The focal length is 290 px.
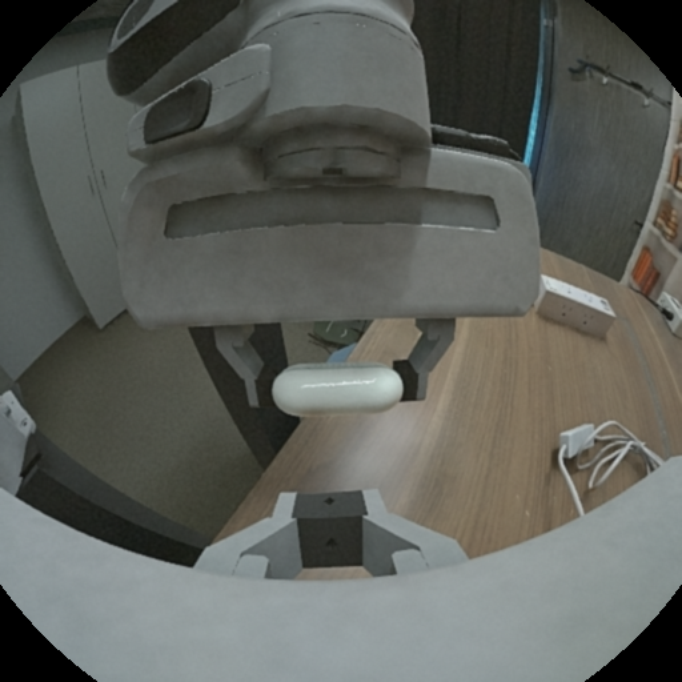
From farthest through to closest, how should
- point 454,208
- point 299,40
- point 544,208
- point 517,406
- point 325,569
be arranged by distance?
point 544,208
point 517,406
point 325,569
point 454,208
point 299,40

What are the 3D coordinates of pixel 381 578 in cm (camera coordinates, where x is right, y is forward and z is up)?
(0.6, 3.1, -3.3)

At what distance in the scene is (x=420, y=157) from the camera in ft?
0.312

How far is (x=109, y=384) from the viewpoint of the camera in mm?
1322

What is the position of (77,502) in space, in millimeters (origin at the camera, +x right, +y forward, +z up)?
(-367, 236, -226)

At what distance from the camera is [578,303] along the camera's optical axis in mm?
331

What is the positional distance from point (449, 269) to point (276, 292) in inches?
2.79

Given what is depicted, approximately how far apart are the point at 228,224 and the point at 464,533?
256 millimetres

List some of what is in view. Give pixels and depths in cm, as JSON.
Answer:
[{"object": "white cable", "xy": [637, 446], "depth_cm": 18.3}, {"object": "white power strip", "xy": [578, 311], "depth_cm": 33.8}]

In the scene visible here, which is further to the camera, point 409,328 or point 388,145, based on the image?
point 409,328

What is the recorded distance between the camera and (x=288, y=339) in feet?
5.264

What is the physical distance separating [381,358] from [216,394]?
122.1cm

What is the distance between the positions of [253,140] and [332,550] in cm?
13.7

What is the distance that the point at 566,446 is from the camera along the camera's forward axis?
0.197 m

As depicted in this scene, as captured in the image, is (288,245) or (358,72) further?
(288,245)

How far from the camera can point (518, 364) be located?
0.307 metres

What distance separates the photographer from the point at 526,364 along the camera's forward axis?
1.007 feet

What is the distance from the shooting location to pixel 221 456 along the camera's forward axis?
3.554 ft
